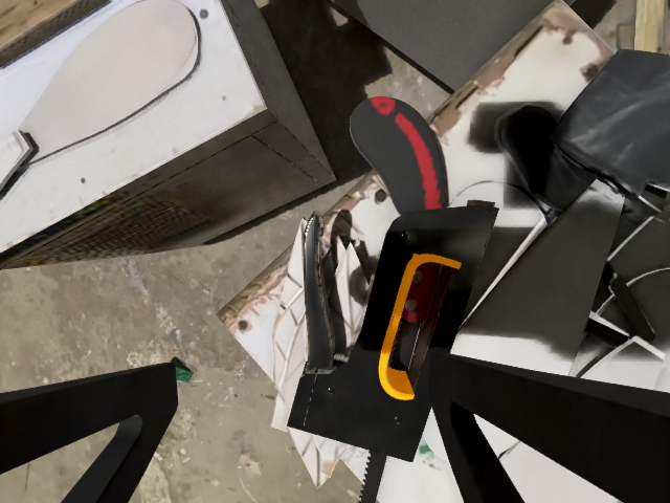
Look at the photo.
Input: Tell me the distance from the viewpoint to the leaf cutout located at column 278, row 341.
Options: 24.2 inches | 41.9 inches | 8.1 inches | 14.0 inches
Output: 8.1 inches
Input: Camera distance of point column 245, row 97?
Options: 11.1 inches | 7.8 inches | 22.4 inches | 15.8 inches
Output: 7.8 inches
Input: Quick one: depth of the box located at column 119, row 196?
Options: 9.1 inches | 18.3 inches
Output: 9.1 inches
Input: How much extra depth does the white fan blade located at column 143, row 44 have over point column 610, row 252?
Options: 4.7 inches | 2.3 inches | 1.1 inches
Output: 1.1 inches
